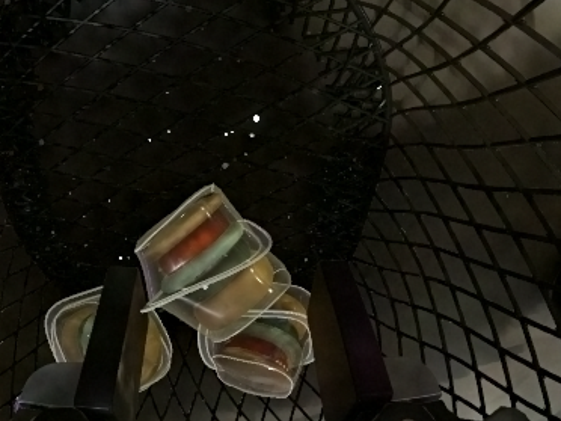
depth of the burger at pixel [217, 257] - 3.2 inches.
point [401, 313] depth value - 6.1 inches.
camera range to point [53, 163] - 3.7 inches.
farther of point [118, 364] and point [475, 62] - Point [475, 62].
point [14, 225] vs point [426, 199] nearer - Point [14, 225].
depth to point [168, 139] - 3.8 inches.
direct distance point [168, 139]–the burger at pixel [217, 257] - 1.4 inches.
Distance (point [53, 163], point [426, 199]) - 4.5 inches.
